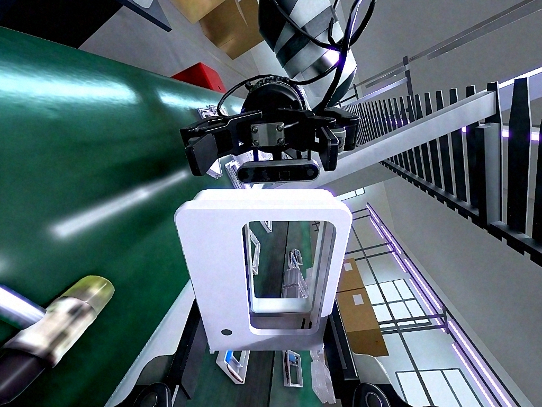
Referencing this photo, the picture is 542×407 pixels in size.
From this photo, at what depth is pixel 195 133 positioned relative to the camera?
0.171 metres

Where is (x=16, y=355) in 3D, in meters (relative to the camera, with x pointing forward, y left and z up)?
(0.112, 0.149, -0.089)

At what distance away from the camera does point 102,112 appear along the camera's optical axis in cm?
23.4

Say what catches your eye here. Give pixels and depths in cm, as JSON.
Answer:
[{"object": "mallet", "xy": [30, 356], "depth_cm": 11.5}, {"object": "white housing", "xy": [287, 355], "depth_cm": 43.5}]

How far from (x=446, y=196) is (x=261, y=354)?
681 millimetres

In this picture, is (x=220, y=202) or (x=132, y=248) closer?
(x=220, y=202)

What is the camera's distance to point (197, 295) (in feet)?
0.291

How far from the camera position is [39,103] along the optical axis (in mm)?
180

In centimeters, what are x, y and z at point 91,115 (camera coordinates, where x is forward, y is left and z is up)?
(22.1, 20.8, 10.1)

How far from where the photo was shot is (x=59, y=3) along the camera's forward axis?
1.096 feet

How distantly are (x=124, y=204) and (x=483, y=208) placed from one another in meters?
0.707

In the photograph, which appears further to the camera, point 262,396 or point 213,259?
point 262,396

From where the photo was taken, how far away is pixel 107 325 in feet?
0.568

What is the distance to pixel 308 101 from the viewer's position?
31.2cm

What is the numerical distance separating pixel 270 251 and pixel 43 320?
1.638ft

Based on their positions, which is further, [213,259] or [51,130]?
[51,130]

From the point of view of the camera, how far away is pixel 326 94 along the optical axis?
0.532 feet

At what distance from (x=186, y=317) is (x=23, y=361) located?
150 millimetres
